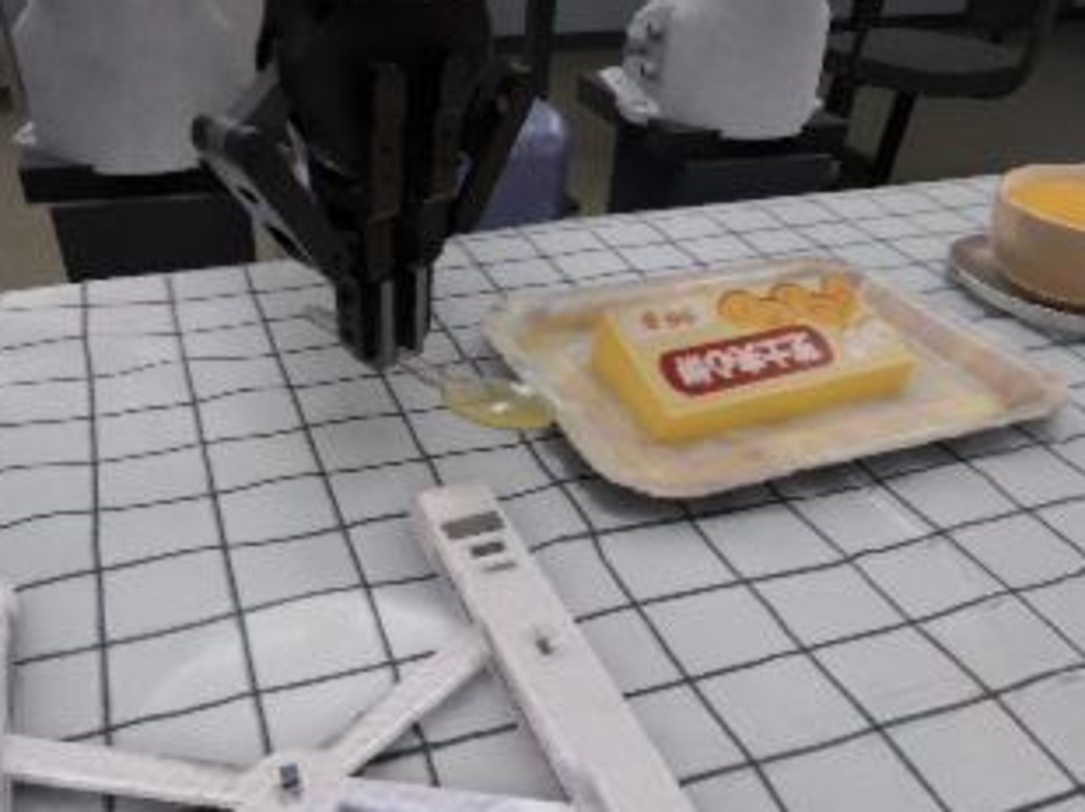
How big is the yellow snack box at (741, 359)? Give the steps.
Actual size ≈ 15.2 cm
Opposite edges: (605, 381), (895, 336)
Size in the image = √((895 − 605)² + (381 − 336)²) = 293 px
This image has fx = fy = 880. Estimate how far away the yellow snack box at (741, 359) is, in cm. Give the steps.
Depth = focal length × actual size / size in the image = 880 × 15.2 / 293 = 45.7 cm
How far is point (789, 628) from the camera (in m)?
0.323
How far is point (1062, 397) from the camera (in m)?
0.418
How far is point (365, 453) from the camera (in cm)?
40.1
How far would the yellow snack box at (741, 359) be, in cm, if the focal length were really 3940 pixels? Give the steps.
Depth = focal length × actual size / size in the image = 3940 × 15.2 / 293 = 204.4 cm
